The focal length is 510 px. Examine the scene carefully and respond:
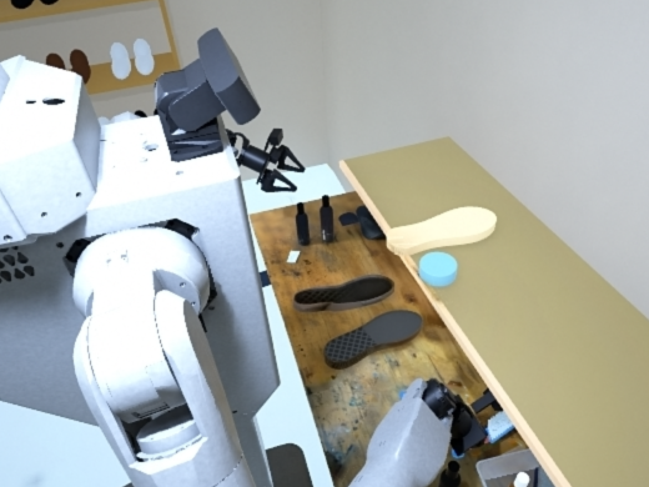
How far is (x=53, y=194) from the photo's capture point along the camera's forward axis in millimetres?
503

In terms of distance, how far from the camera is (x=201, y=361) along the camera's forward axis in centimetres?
51.0

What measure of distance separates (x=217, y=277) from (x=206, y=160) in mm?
155

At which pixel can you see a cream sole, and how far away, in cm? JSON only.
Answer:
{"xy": [471, 227], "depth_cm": 115.0}

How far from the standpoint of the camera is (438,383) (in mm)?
907

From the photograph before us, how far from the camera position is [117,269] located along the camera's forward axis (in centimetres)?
53.6

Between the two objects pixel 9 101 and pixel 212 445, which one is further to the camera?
pixel 9 101

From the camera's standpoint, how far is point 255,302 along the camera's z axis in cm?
70.0

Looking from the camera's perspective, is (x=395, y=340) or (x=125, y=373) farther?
(x=395, y=340)

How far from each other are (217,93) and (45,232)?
0.22 metres

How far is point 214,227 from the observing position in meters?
0.60

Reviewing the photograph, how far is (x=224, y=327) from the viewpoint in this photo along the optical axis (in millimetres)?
712

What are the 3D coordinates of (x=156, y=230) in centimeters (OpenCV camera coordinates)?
(-19.2, -1.5, 58.1)

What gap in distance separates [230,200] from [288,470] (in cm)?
121.9

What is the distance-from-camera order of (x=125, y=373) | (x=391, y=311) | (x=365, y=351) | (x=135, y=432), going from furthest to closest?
(x=391, y=311), (x=365, y=351), (x=135, y=432), (x=125, y=373)

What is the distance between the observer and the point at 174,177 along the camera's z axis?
0.56m

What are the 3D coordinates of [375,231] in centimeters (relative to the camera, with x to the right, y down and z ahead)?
(15.6, -3.6, 158.1)

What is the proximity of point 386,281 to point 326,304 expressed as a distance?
185 mm

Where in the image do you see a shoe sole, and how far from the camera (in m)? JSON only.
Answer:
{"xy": [392, 325], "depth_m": 1.297}
